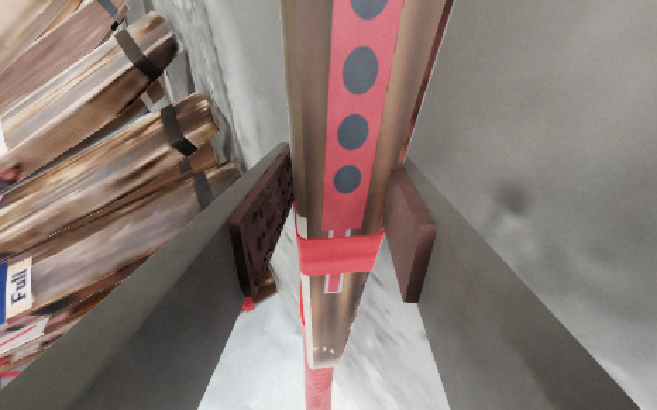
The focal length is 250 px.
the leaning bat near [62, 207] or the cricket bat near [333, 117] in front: The cricket bat
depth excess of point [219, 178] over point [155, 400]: 387 millimetres
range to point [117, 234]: 380 millimetres
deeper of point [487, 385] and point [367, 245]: Point [367, 245]
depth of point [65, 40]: 472 millimetres
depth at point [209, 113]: 373 millimetres
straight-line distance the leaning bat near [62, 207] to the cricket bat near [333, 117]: 457 millimetres
